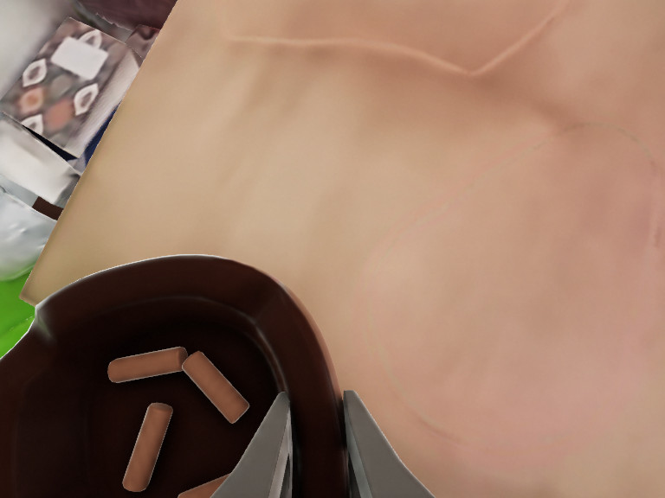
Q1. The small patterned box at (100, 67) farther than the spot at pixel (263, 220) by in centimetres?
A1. 24.6

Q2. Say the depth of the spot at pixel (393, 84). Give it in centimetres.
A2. 19.9

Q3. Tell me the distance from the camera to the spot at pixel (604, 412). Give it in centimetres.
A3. 16.6

